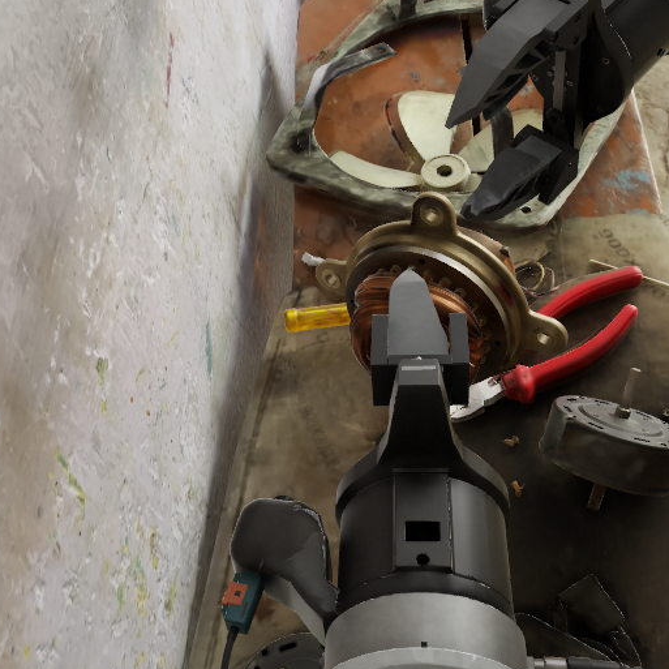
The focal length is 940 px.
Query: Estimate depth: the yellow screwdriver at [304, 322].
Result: Approx. 76.4 cm.
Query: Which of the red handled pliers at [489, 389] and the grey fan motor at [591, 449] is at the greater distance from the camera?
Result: The red handled pliers.
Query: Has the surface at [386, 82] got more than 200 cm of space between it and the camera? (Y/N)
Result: N.
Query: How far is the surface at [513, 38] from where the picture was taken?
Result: Approx. 48.4 cm.
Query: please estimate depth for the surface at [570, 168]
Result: Approx. 58.4 cm.
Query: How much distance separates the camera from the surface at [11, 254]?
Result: Approx. 47.4 cm.
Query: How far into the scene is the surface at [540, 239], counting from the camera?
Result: Approx. 79.1 cm.
